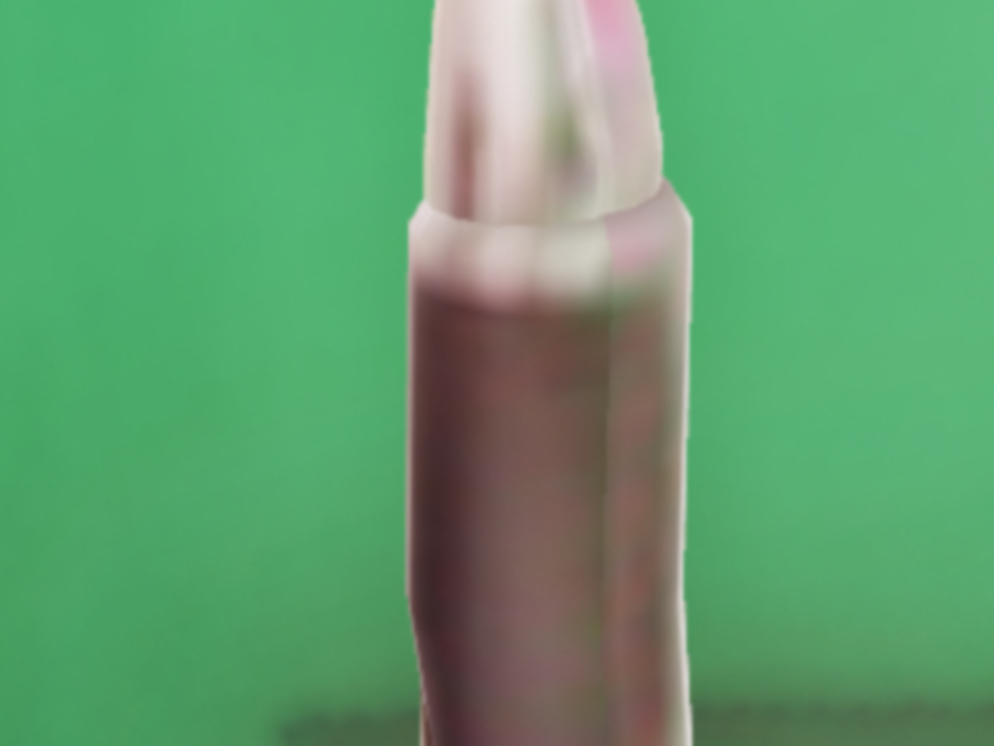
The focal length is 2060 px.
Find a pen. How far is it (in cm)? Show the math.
Position in the image: (551, 632)
Endpoints: (405, 484), (686, 480)
Apparent size = √((686 - 405)² + (484 - 480)²) = 281 px
Actual size ≈ 1.1 cm
Distance from the camera = focal length × actual size / apparent size = 2060 × 1.1 / 281 = 8.1 cm
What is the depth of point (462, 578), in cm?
8.3
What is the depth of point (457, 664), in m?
0.085
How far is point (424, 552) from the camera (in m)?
0.085
